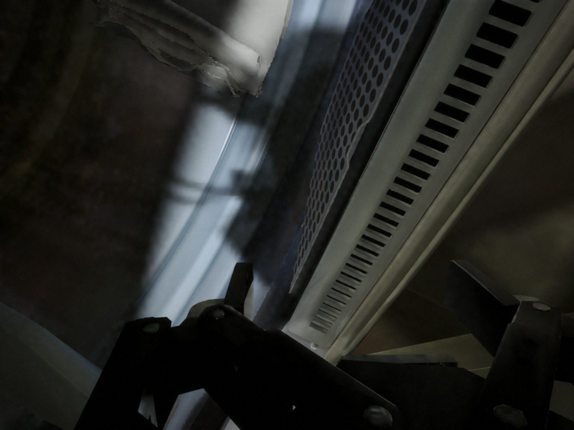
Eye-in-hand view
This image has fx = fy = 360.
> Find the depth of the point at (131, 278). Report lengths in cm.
40.6 cm
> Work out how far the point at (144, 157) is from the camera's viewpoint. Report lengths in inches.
17.6 in
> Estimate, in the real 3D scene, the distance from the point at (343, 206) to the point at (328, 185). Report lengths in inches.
1.4 in
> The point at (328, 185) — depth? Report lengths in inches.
10.0 in
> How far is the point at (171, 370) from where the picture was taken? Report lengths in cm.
10.3 cm
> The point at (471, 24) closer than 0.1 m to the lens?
No
